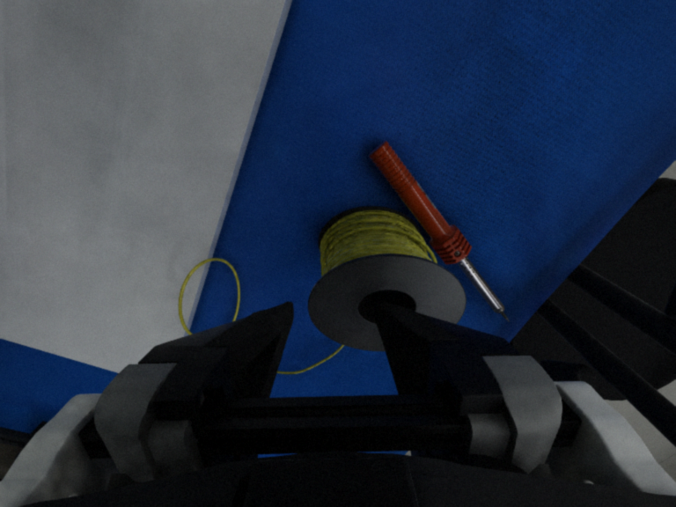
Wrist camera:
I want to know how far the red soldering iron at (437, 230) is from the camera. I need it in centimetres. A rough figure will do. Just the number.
23
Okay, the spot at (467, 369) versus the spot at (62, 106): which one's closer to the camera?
spot at (467, 369)
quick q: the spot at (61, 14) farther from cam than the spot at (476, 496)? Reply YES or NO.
YES.
